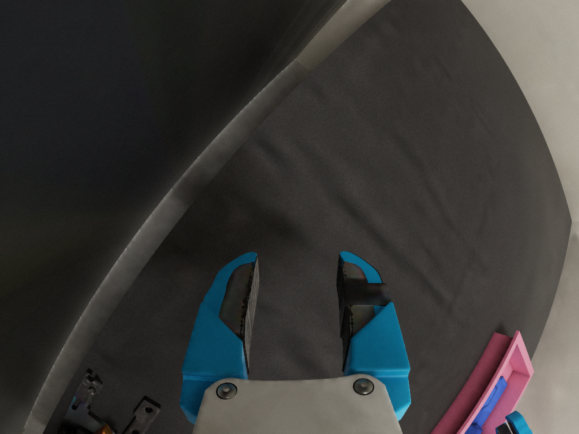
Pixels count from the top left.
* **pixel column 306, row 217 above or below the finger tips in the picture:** above
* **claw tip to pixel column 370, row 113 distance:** 10.7 inches
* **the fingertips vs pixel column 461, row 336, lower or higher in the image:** higher
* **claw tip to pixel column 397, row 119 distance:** 12.1 inches
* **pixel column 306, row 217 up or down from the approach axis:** down
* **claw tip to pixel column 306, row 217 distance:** 5.9 inches
